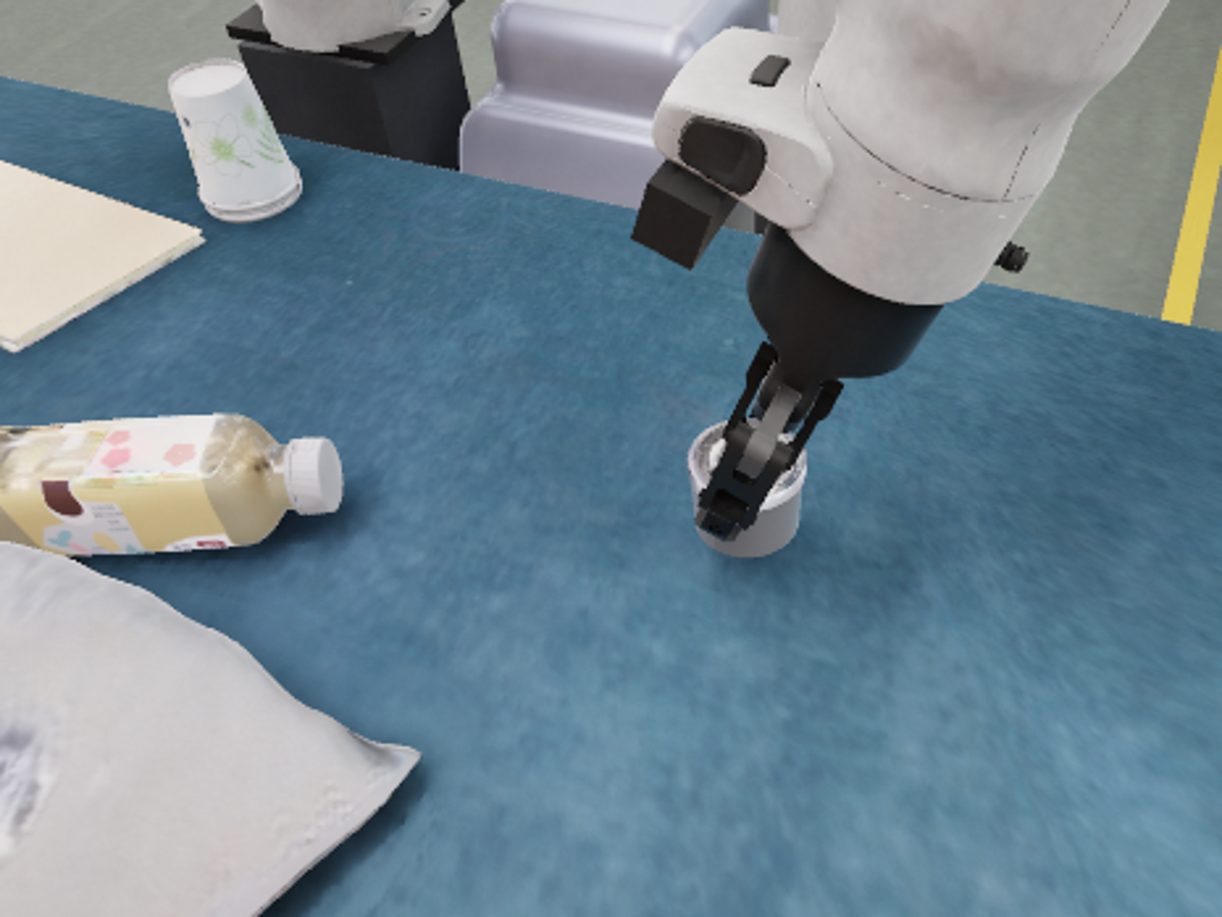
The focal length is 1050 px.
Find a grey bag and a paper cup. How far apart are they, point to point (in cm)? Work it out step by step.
Grey bag: pixel (59, 844), depth ≈ 42.5 cm
Paper cup: pixel (206, 95), depth ≈ 70.9 cm
Offset in the image plane ≈ 44.3 cm
Depth offset = 70.9 - 42.5 = 28.4 cm
Distance = √(offset in the image plane² + depth offset²) = √(44.3² + 28.4²) = 52.6 cm
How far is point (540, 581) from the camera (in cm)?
55.9
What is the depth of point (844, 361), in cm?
40.1
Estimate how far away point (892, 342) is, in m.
0.396
